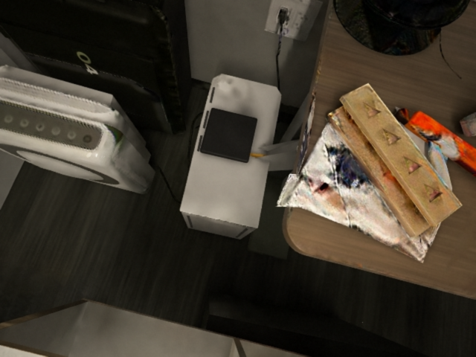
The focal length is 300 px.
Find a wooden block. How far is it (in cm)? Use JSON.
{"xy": [425, 186], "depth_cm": 41.8}
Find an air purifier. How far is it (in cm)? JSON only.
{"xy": [29, 118], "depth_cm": 72.1}
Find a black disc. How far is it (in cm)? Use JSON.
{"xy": [368, 28], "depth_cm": 53.1}
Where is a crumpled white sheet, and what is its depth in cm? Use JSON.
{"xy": [343, 194], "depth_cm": 44.5}
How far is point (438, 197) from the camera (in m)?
0.411
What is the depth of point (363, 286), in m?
1.174
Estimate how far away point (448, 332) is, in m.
1.159
